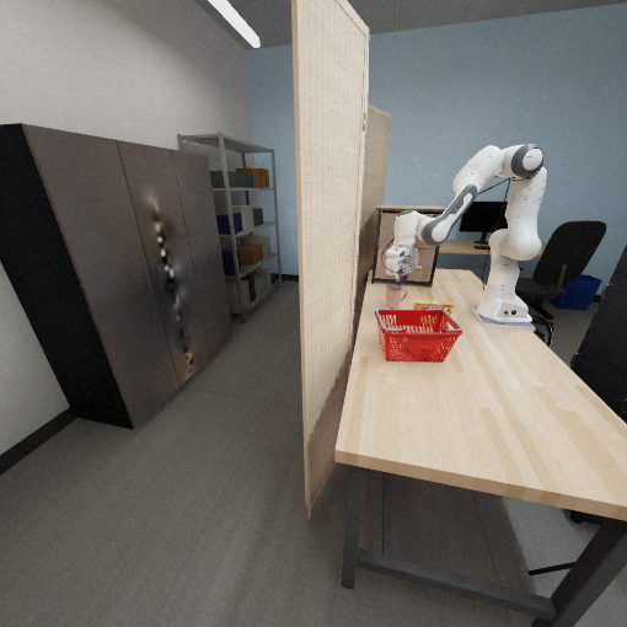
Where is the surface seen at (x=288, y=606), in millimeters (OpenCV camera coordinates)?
(-89, 1055, 999)

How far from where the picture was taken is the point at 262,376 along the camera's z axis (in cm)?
221.5

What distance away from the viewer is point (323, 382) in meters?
1.092

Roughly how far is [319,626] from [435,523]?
0.618 meters

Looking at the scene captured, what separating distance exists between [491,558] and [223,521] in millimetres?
1135

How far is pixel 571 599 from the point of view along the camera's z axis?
2.567 ft

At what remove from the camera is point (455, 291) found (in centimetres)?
171.0

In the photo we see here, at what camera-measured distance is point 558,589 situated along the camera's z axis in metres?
0.831

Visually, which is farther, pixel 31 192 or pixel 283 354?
pixel 283 354

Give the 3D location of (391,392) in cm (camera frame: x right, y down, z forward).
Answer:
(24.8, 25.1, 87.7)

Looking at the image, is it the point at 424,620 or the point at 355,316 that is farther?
the point at 355,316

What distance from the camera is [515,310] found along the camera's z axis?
1.263m

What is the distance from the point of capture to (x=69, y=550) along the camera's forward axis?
1.161 meters

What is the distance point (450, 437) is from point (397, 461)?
0.171 metres

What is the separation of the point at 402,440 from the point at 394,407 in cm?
11.8

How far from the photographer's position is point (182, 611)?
98.9 cm

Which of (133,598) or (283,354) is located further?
(283,354)
